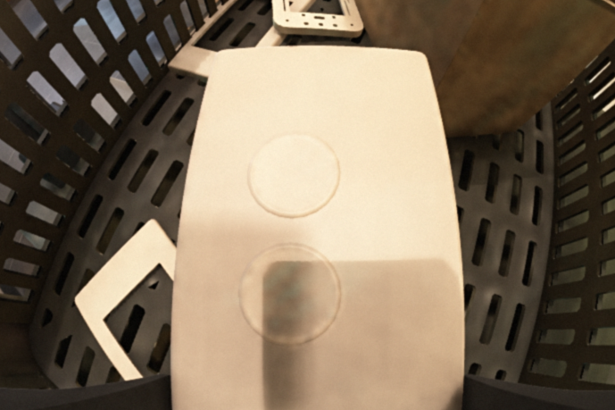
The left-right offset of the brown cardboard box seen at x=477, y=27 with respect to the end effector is 6 centimetres right.
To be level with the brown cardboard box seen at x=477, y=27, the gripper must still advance 3 centimetres.
